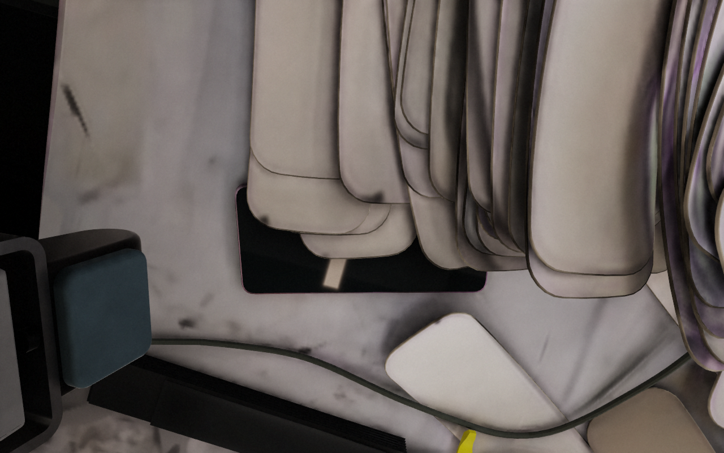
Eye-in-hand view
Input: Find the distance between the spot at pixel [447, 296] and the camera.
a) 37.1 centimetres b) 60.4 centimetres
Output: a
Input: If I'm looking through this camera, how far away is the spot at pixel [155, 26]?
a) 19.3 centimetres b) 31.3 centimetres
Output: b
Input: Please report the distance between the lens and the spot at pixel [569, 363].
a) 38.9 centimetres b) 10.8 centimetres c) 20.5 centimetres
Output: a
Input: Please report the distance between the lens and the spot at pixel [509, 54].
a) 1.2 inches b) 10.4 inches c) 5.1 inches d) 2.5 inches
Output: b
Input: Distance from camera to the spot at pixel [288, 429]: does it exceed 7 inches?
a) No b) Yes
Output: b
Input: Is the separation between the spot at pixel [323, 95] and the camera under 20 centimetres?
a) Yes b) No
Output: b
